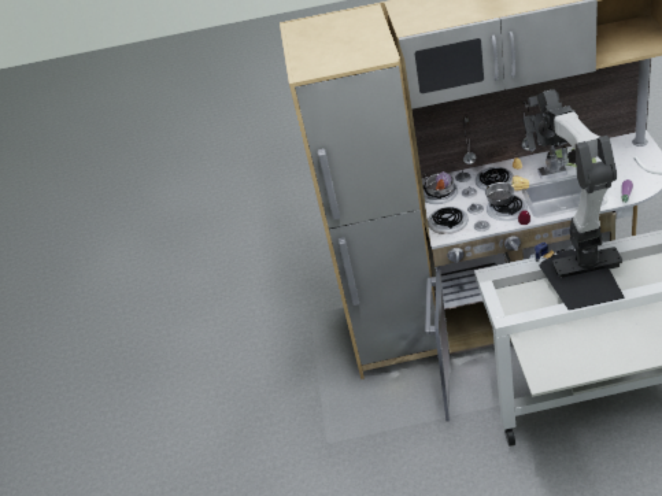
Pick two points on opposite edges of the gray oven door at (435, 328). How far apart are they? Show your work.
True size ≈ 49.4 cm
Edges: (430, 278), (446, 421)
Apparent size = sqrt((446 - 430)^2 + (421 - 278)^2) = 144 px
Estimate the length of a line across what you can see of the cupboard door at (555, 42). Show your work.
True size ≈ 28.4 cm
Edges: (501, 53), (596, 34)
Apparent size = sqrt((596 - 501)^2 + (53 - 34)^2) = 97 px
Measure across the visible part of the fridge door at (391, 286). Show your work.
True size ≈ 27.6 cm
Edges: (345, 296), (427, 279)
Apparent size = sqrt((427 - 345)^2 + (296 - 279)^2) = 84 px
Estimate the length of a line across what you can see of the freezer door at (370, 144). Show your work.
True size ≈ 28.7 cm
Edges: (312, 157), (409, 137)
Apparent size = sqrt((409 - 312)^2 + (157 - 137)^2) = 99 px
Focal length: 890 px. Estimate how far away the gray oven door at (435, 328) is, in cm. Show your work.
Depth = focal length * true size / apparent size = 890 * 49.4 / 144 = 305.3 cm
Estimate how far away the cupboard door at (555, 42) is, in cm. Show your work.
Depth = focal length * true size / apparent size = 890 * 28.4 / 97 = 260.6 cm
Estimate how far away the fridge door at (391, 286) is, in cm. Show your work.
Depth = focal length * true size / apparent size = 890 * 27.6 / 84 = 292.4 cm
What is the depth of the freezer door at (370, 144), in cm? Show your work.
Depth = focal length * true size / apparent size = 890 * 28.7 / 99 = 258.0 cm
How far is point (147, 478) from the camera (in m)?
2.982
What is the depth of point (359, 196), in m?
2.668
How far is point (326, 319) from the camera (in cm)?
344.3
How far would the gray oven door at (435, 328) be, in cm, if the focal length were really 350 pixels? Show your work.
Depth = focal length * true size / apparent size = 350 * 49.4 / 144 = 120.1 cm
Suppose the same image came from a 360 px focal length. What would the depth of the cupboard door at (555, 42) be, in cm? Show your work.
Depth = focal length * true size / apparent size = 360 * 28.4 / 97 = 105.4 cm
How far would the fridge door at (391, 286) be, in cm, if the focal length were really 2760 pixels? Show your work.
Depth = focal length * true size / apparent size = 2760 * 27.6 / 84 = 906.9 cm
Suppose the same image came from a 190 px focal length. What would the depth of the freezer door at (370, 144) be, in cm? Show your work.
Depth = focal length * true size / apparent size = 190 * 28.7 / 99 = 55.1 cm
